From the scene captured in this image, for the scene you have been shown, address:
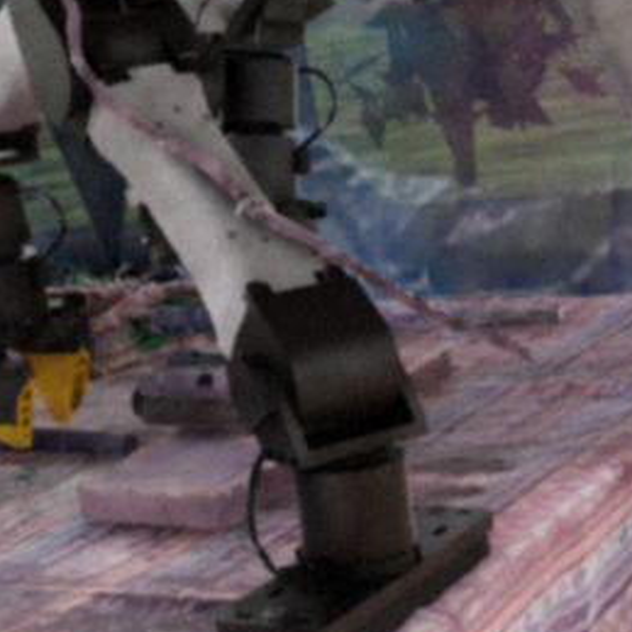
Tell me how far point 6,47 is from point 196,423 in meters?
0.307

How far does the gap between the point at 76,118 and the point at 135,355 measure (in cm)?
62.5

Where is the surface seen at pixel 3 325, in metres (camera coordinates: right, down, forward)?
(-0.234, 0.007, 1.334)

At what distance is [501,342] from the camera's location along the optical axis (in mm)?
1013

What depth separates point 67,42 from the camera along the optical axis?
3.481ft

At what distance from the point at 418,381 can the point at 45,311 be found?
0.305 m

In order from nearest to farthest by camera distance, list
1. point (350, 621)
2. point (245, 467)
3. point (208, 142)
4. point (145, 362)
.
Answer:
point (350, 621) < point (208, 142) < point (245, 467) < point (145, 362)

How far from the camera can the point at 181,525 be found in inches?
45.52

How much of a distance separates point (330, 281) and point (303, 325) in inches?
1.57

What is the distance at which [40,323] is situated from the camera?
134.4cm

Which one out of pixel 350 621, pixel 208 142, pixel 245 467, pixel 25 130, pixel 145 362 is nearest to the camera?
pixel 350 621

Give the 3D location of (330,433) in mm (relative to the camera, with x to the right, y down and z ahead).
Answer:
(8, 63, 958)

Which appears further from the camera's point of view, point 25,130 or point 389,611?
point 25,130

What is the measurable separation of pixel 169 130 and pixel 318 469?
22.8 centimetres

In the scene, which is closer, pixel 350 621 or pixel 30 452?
pixel 350 621

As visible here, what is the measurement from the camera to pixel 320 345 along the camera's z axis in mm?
940

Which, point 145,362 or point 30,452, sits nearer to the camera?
point 30,452

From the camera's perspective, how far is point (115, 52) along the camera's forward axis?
42.29 inches

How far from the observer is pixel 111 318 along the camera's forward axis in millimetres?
1748

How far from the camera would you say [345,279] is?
3.211ft

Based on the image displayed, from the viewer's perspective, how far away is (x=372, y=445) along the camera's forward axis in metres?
0.944

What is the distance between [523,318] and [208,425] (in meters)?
0.480

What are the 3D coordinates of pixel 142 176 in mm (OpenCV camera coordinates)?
(-102, -82, 1050)
